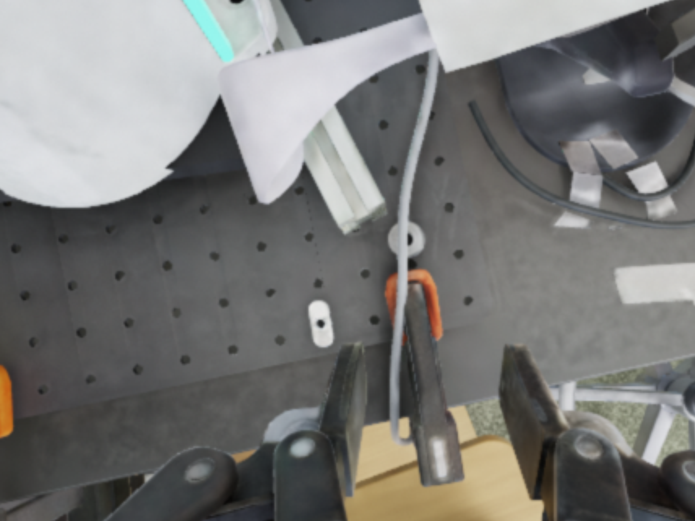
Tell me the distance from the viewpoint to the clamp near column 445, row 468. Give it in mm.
178 mm
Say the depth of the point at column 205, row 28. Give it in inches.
7.3 in
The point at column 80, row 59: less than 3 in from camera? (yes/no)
No
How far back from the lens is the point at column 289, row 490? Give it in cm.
7.4 cm
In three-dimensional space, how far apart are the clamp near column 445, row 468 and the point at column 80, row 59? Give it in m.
0.204 m
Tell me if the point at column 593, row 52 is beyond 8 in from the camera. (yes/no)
No
